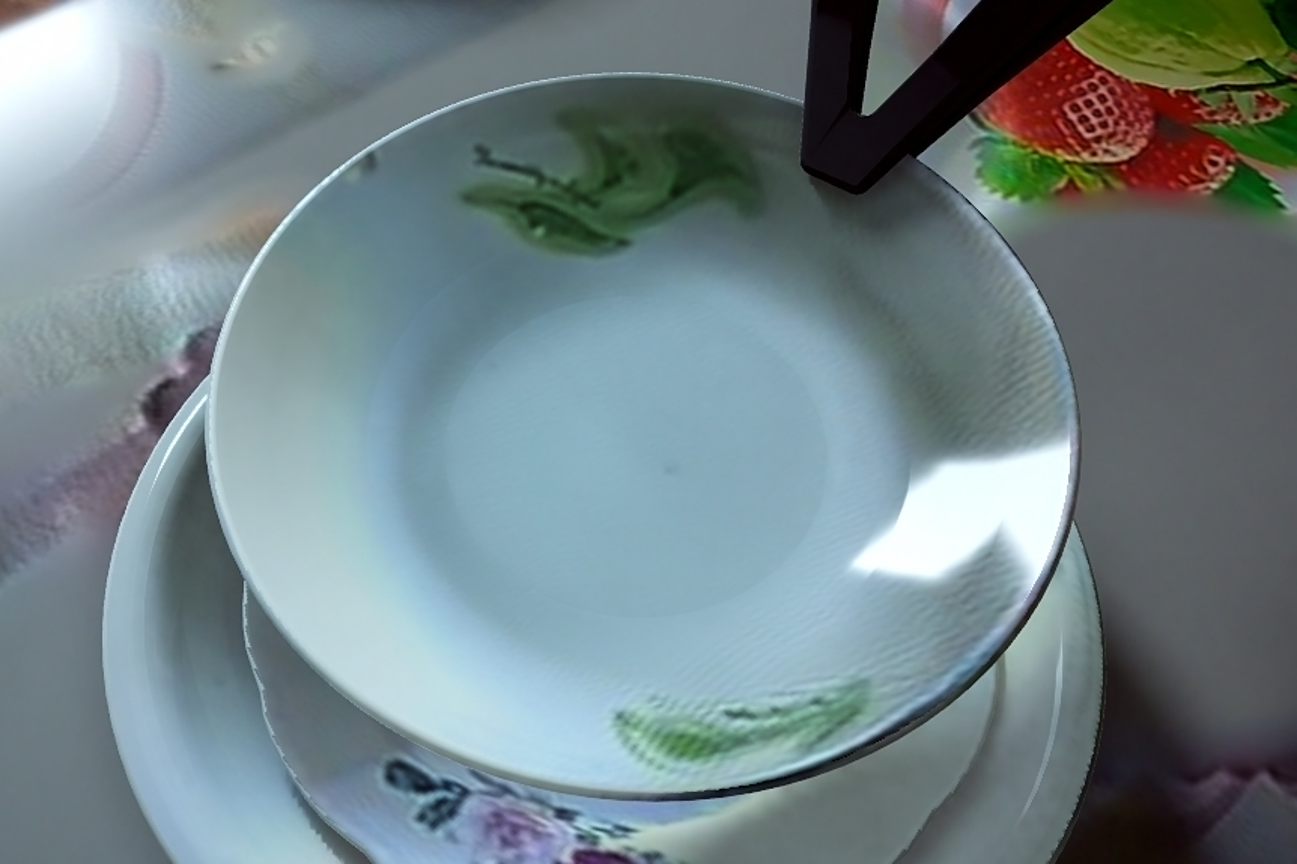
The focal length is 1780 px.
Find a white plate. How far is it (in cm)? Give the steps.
Location: (613, 492)
Endpoints: (204, 437), (1081, 437)
Span in pixels = 1081 - 204 = 877 px
True span ~ 16.3 cm
Distance = focal length * true span / span in pixels = 1780 * 16.3 / 877 = 33.1 cm
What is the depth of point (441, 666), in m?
0.314
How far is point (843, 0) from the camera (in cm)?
36.4
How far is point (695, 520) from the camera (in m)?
0.345
